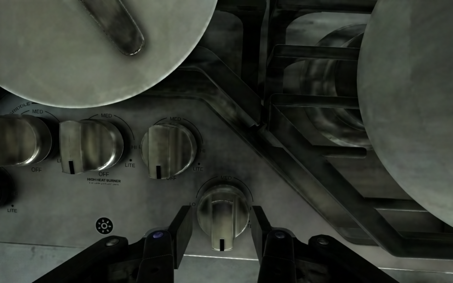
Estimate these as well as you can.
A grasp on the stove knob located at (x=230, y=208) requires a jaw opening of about 4.1cm.
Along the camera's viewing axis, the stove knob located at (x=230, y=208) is 13.5cm out.
